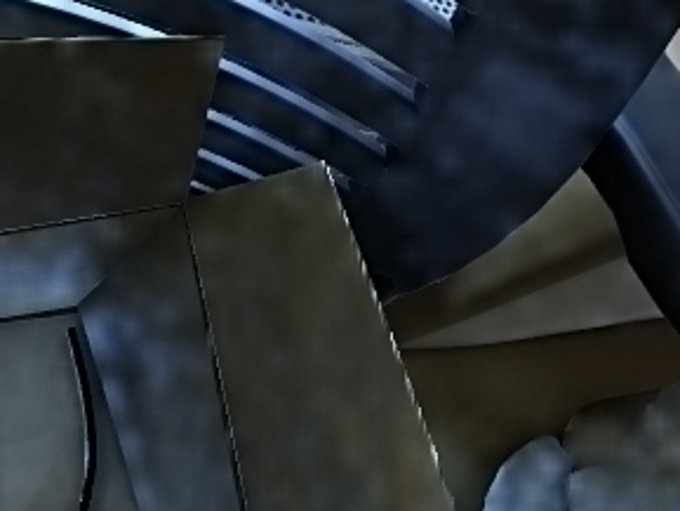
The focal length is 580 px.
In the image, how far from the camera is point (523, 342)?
543 millimetres

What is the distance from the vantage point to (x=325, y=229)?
164mm

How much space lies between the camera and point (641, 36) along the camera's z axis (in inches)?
6.66

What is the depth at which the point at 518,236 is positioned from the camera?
344 millimetres

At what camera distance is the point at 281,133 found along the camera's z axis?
211mm

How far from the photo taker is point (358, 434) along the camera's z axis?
168 millimetres

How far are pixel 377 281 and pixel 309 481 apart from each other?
11.8 centimetres

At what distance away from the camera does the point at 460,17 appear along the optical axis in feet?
0.565

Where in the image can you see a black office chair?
[476, 154]

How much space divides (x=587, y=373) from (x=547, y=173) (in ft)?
1.323

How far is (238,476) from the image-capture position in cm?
21.7

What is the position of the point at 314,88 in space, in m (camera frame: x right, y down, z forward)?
(-0.010, -0.055, 0.192)

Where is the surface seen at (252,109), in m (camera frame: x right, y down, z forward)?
(-0.033, -0.051, 0.202)
